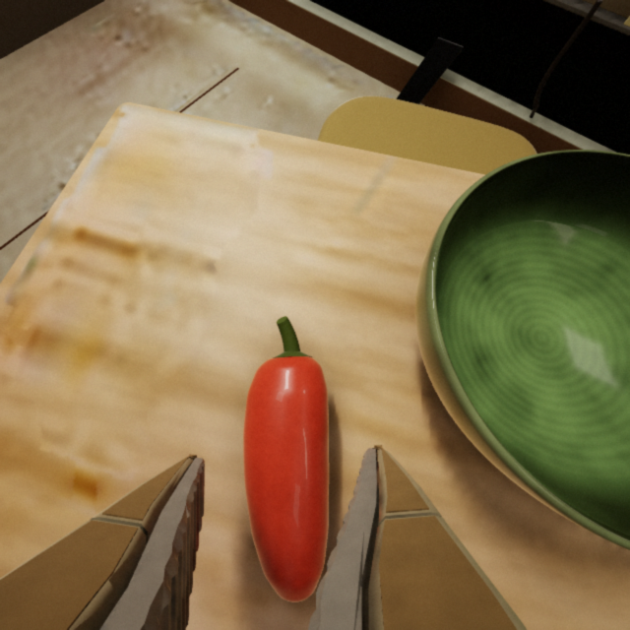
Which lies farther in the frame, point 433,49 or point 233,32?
point 233,32

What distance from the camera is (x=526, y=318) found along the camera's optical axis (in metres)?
0.174

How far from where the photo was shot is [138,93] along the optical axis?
0.903 metres

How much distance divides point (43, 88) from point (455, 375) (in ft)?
4.890

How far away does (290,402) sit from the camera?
0.425 feet

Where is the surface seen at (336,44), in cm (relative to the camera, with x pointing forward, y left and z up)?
(92.5, -7.3, 93.4)

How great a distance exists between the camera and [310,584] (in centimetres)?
12.0

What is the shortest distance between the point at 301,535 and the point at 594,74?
109.5 cm

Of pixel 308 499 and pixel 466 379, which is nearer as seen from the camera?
pixel 308 499

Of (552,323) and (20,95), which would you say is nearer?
(552,323)

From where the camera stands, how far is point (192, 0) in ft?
3.467

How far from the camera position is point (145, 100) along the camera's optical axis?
2.926 feet

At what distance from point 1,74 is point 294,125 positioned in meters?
1.046

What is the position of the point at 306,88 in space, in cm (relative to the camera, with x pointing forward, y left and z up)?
(91.4, 2.9, 77.5)

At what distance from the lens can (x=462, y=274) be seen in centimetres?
16.9

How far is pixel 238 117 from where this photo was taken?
2.859 feet

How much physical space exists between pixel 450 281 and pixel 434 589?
154 mm
